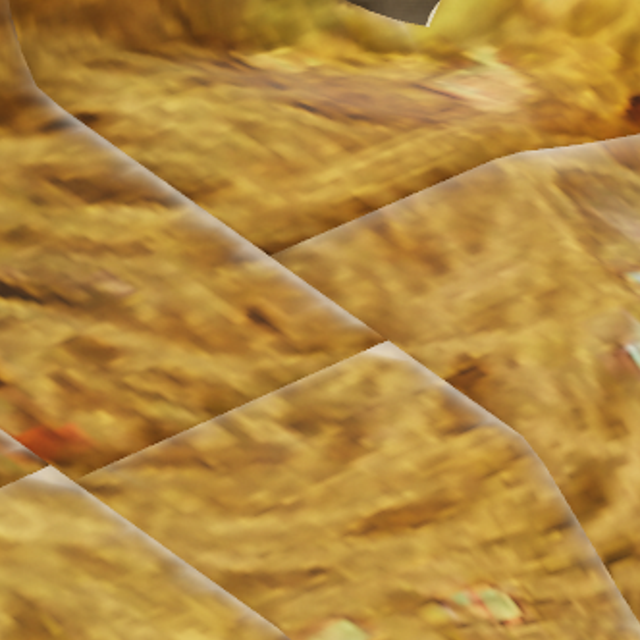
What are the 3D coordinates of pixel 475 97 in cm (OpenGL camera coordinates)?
(1.7, 2.4, -54.8)

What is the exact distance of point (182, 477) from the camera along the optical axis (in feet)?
1.619

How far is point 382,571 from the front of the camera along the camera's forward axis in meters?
0.482

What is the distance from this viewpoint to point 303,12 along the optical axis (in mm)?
563

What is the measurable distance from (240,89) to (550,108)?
0.034 m

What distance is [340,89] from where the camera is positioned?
549 mm

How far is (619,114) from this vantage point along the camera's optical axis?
55.0 centimetres

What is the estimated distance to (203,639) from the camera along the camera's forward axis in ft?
1.560

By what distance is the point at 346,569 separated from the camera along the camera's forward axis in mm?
483

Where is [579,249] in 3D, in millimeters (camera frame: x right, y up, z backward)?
(27, 7, -521)

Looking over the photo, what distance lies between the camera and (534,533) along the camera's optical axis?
0.490 meters

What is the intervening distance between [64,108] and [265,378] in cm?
5.1

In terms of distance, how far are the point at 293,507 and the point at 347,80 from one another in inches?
3.07

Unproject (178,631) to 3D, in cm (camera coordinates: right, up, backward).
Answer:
(-1.3, -3.0, -47.6)

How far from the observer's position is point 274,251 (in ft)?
1.709

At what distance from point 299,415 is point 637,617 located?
0.040 metres

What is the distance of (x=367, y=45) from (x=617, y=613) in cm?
9.8

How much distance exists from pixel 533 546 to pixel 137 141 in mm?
74
